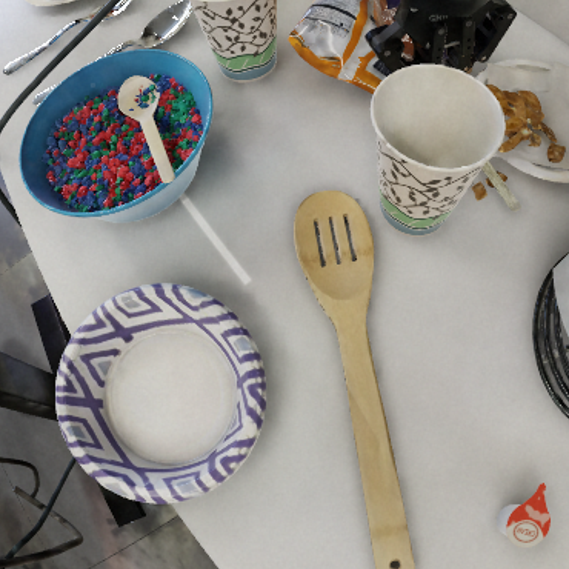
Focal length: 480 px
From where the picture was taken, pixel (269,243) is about 37.7cm away.
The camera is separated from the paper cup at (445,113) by 31.7cm.
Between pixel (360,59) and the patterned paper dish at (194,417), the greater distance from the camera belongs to pixel (360,59).
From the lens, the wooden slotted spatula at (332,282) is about 35.3cm away.
